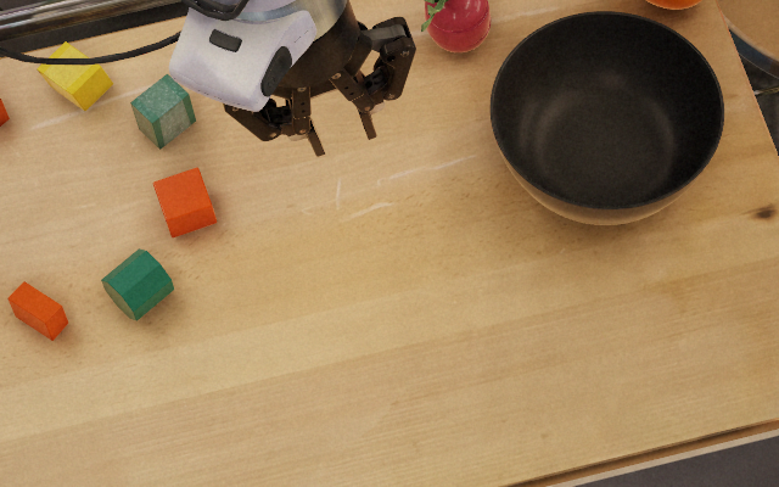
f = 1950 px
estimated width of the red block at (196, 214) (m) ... 0.04
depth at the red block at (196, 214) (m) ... 1.44
